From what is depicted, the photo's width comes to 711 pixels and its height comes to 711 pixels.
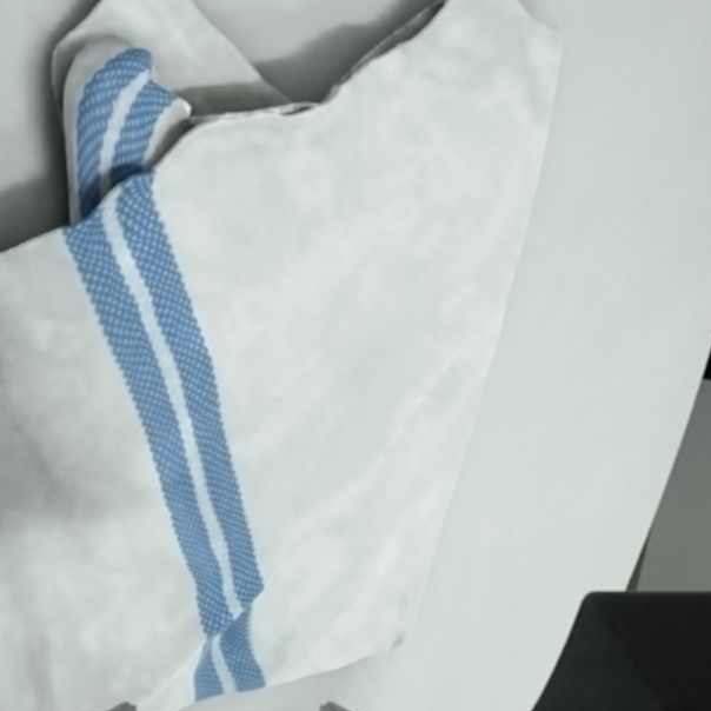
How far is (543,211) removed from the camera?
1.230ft

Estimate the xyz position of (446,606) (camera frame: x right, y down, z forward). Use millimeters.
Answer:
(43, 128, 425)

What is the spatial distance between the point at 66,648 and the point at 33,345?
3.23 inches

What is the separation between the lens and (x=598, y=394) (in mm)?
534

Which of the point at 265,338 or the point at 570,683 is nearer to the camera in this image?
the point at 570,683

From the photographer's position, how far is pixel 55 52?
146 mm

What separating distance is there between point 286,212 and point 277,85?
0.037 m

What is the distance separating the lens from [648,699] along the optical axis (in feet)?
0.147

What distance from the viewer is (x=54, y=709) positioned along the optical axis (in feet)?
0.607

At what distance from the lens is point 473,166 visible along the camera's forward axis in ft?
0.891

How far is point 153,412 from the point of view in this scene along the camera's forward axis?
18.1 cm

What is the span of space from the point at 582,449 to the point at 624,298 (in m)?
0.100

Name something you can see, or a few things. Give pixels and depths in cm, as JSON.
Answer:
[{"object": "white cloth", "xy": [133, 409], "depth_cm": 17.5}]

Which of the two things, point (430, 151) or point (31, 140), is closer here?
point (31, 140)

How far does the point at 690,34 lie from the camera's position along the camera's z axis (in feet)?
1.542

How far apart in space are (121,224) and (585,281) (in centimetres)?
33.9

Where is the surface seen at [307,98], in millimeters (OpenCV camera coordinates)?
(-14, -72, 218)
